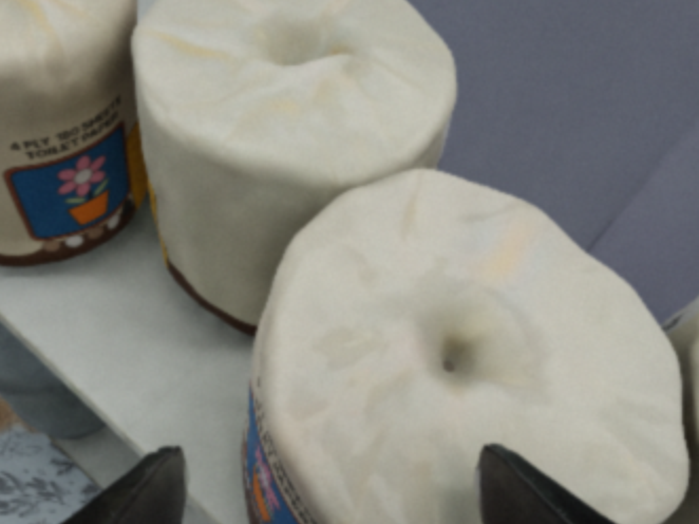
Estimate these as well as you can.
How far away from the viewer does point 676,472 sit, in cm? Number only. 15.0
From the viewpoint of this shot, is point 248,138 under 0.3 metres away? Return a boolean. true
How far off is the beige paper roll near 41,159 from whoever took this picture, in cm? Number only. 22.9
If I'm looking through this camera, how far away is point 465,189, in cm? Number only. 19.1
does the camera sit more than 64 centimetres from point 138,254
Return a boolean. false
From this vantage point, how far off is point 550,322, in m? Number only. 0.169
